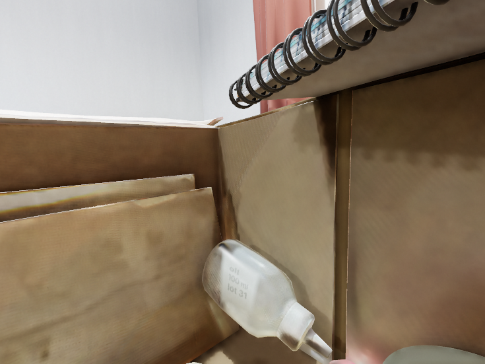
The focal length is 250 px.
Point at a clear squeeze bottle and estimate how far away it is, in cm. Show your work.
Position in the image: (259, 300)
Edges: (207, 257), (284, 316)
Size in the image = √((284 − 207)² + (316 − 257)²) = 97 px
Real size ≈ 8.0 cm
Distance = focal length × real size / size in the image = 250 × 8.0 / 97 = 20.6 cm
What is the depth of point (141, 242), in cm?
21.1
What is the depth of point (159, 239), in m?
0.22
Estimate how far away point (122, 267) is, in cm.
19.9
